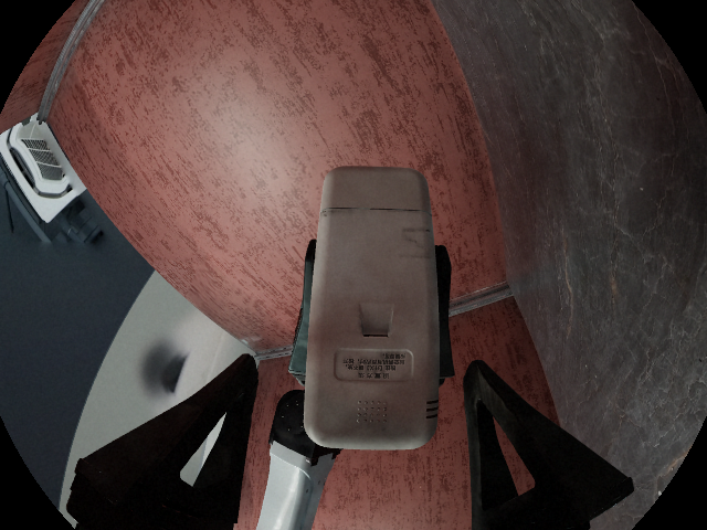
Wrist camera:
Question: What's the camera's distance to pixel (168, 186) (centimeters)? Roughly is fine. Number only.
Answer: 49

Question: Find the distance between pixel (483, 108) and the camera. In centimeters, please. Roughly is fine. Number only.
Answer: 33

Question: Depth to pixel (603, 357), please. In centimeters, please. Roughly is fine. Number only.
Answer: 19

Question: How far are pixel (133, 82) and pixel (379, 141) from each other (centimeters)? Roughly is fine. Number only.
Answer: 55

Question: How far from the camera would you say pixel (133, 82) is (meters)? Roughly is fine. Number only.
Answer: 0.32

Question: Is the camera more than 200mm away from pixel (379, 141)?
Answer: Yes.

